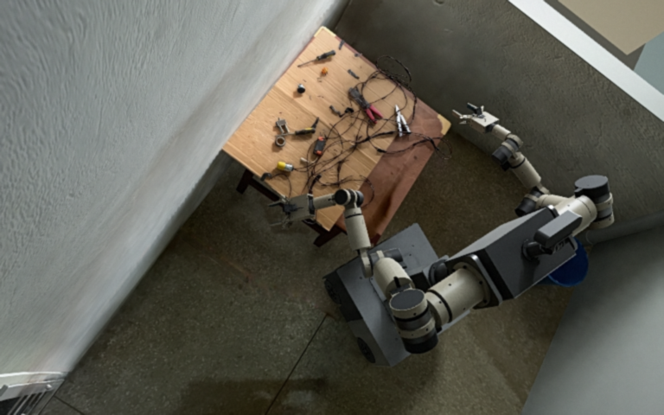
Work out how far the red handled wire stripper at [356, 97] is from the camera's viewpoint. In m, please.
2.46 m, roughly.
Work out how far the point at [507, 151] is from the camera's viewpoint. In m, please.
2.22 m, roughly.
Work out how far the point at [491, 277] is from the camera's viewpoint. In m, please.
1.78 m, roughly.
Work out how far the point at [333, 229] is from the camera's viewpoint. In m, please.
2.63 m, roughly.
